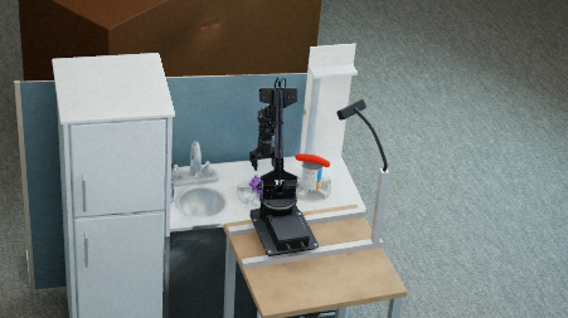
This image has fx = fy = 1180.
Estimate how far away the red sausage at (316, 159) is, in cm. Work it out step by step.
Actual size ~ 11.1 cm
Opposite edges: (295, 155), (331, 163)
Apparent size = sqrt((331 - 295)**2 + (163 - 155)**2) = 37 px
Depth = focal length * actual size / apparent size = 1180 * 11.1 / 37 = 354.0 cm
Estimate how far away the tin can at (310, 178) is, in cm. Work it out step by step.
Actual size ~ 8.2 cm
Opposite edges: (309, 189), (312, 163)
Apparent size = sqrt((312 - 309)**2 + (189 - 163)**2) = 26 px
Depth = focal length * actual size / apparent size = 1180 * 8.2 / 26 = 372.2 cm
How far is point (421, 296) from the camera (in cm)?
404.9
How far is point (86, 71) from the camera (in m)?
3.321
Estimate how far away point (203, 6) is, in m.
4.277
